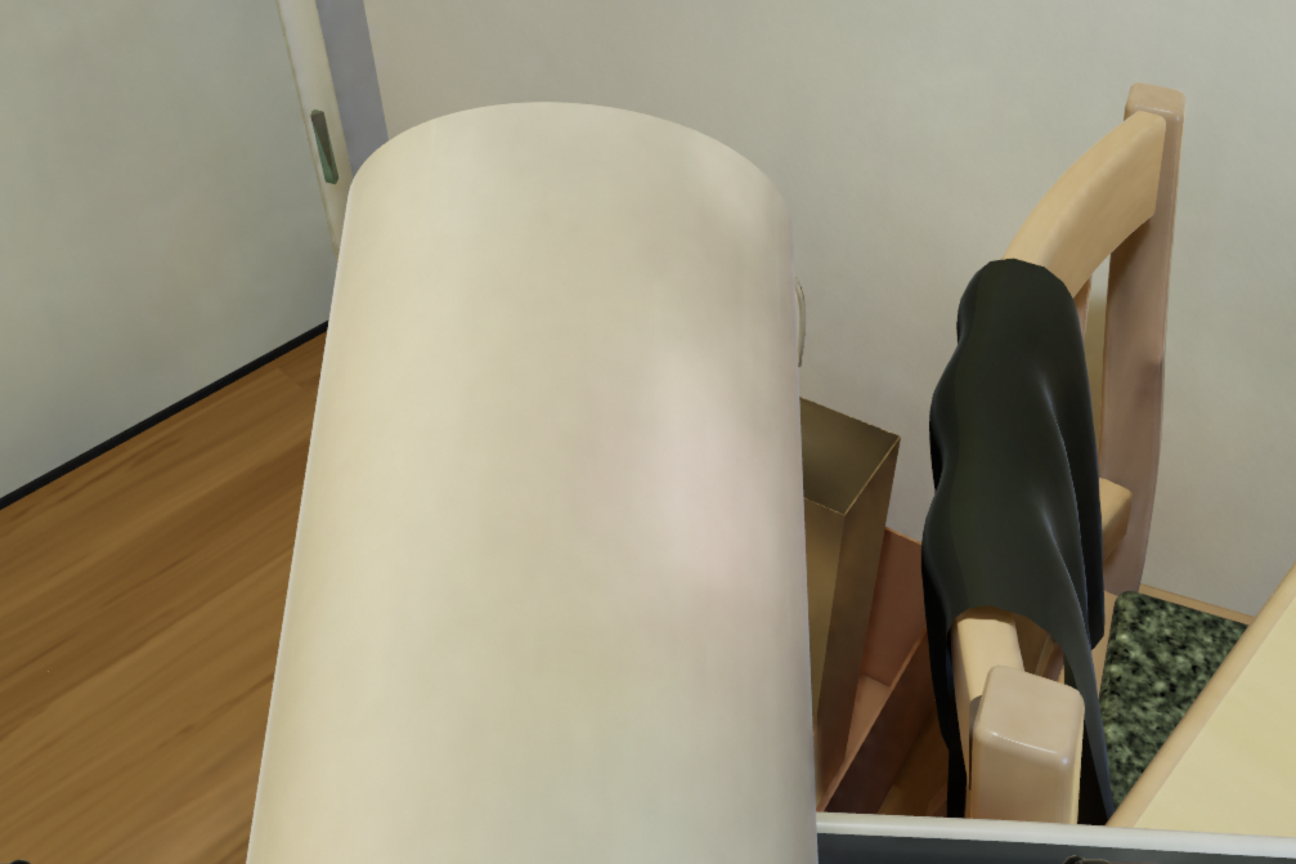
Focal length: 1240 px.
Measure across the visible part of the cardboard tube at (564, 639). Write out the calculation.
True size ≈ 4.2 cm
Endpoints: (280, 639), (809, 639)
Apparent size = 809 - 280 = 529 px
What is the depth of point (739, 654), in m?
0.095
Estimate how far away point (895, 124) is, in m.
1.127
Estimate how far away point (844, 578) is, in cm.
102.9
